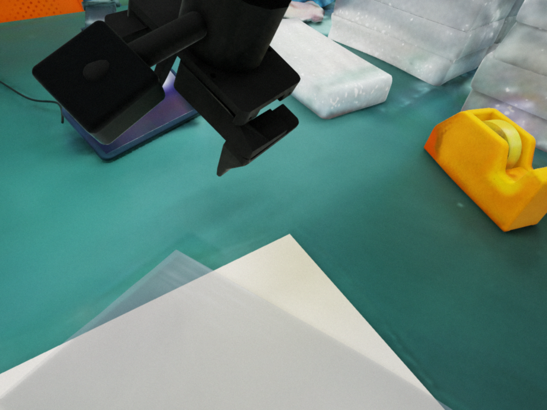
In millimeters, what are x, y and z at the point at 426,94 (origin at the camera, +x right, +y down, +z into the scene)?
(272, -197, 612)

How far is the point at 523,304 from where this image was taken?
32.0 cm

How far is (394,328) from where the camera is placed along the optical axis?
0.29m

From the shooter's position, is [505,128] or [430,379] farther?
[505,128]

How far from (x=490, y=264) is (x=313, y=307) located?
7.68 inches

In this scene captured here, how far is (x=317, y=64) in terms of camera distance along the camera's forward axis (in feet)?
1.85

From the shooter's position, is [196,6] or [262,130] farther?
[262,130]

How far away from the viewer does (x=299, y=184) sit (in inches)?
16.31

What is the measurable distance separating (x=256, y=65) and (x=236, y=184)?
7.77 inches

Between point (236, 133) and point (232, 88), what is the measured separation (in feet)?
0.09

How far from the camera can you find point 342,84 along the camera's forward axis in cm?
51.7

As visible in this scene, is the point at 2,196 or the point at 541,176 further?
the point at 2,196

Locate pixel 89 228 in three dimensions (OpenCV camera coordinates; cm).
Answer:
(-18.3, 2.3, 34.2)

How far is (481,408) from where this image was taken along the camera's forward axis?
0.833 ft

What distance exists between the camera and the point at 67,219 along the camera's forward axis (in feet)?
1.14

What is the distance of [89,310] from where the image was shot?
28.3 centimetres

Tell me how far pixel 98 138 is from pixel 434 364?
28.6 centimetres
